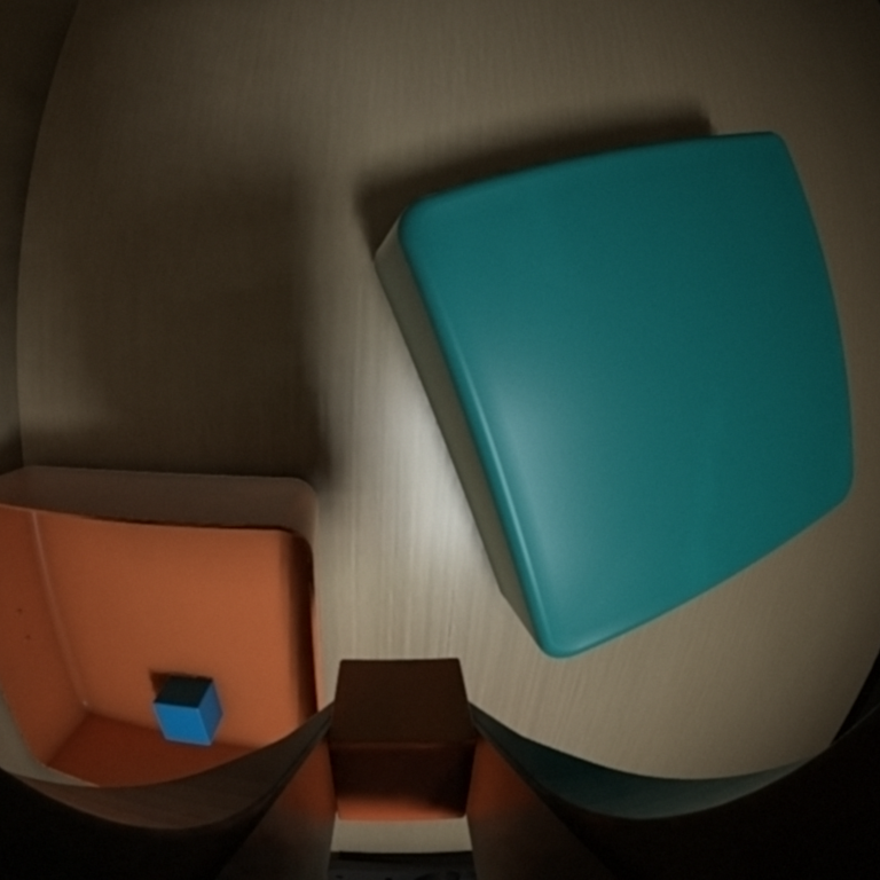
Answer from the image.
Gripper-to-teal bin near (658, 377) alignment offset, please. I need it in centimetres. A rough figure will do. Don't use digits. right nine centimetres and up seven centimetres
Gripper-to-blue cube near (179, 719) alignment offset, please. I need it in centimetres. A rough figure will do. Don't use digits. left twelve centimetres and down twelve centimetres
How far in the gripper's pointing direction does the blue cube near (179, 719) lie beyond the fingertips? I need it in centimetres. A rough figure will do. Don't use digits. six centimetres
